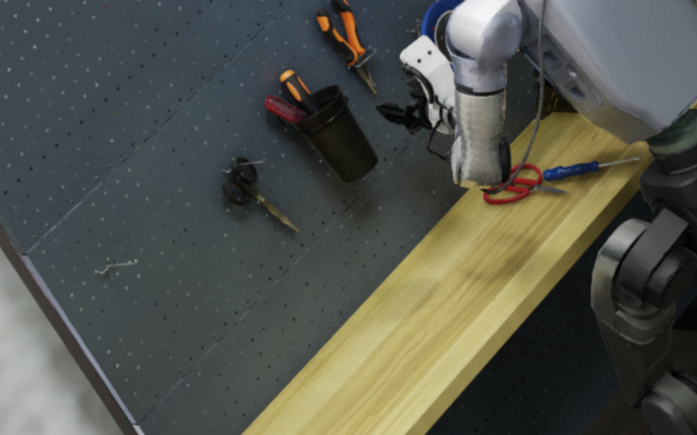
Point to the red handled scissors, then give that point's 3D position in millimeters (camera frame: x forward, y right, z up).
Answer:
(524, 192), at (3770, 259, 37)

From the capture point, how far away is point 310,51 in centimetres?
366.2

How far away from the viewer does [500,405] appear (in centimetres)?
394.4

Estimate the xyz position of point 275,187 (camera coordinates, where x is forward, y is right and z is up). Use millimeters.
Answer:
(3630, -103, 43)

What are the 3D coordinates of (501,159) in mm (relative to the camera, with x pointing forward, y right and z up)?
(3285, 197, 75)

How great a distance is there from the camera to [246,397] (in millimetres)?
3612

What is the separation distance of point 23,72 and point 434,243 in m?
0.75

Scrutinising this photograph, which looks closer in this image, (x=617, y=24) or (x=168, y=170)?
(x=617, y=24)

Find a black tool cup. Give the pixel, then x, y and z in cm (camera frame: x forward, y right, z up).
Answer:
(346, 153), at (358.1, -0.3, 9.0)

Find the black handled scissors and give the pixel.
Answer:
[245, 201]

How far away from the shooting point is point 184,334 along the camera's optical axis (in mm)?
3534

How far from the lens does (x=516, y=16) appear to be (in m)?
3.21

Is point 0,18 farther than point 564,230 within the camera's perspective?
No

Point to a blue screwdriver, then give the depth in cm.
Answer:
[580,169], 373.8 cm

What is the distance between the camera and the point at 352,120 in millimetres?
3583

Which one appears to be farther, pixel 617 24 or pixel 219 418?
pixel 219 418

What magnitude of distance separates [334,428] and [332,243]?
0.32m

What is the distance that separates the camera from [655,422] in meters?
3.58

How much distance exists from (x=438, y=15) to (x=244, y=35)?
1.040ft

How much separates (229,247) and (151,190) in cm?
15.9

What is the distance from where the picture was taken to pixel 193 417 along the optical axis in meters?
3.55
